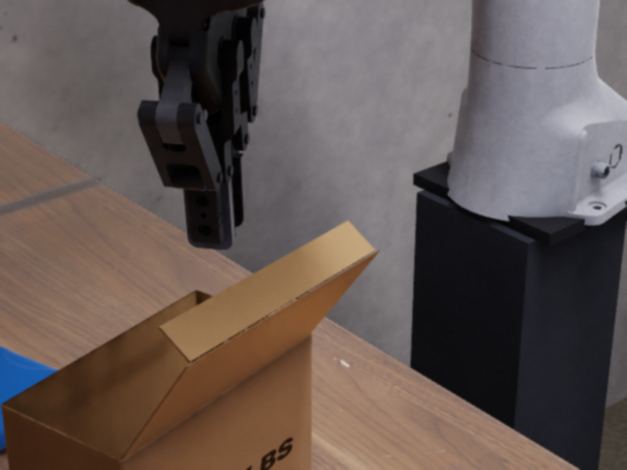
Any idea how far the point at (348, 5) is from the brown cardboard package at (224, 390)?
Somewhere around 1.12 metres.

Can you tell how far the brown cardboard package at (224, 390) is from the camera?
I'd estimate 0.71 metres.

Next, the distance between the point at (547, 408) and the point at (12, 289).
Roughly 0.52 metres.

In this picture, how far from the camera is the point at (518, 108)?
The depth is 1.20 metres.

depth from camera for the point at (263, 179)
The depth is 1.78 metres.

please estimate depth for the point at (597, 453)
Estimated at 1.41 metres.

Is the point at (547, 408) less than 1.9 metres out from the lens? Yes or no?
yes

Estimate how far from the lens the point at (7, 305) is.
Looks like 1.10 metres.

